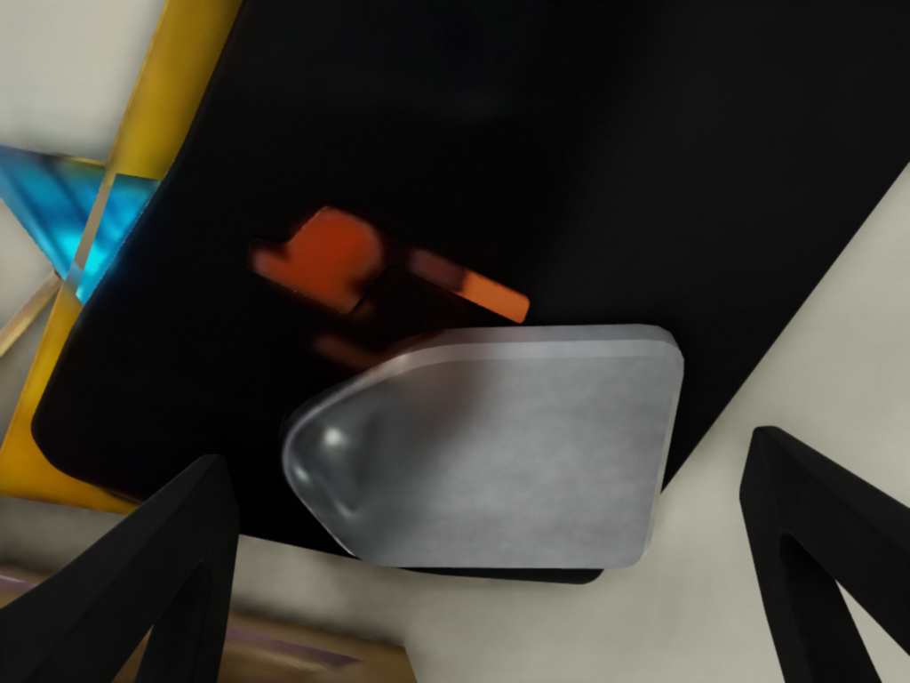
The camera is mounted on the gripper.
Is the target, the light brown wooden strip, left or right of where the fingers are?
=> left
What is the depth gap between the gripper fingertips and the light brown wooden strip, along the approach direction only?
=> 0.5 inches
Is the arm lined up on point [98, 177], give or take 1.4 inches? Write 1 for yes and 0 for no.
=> 0
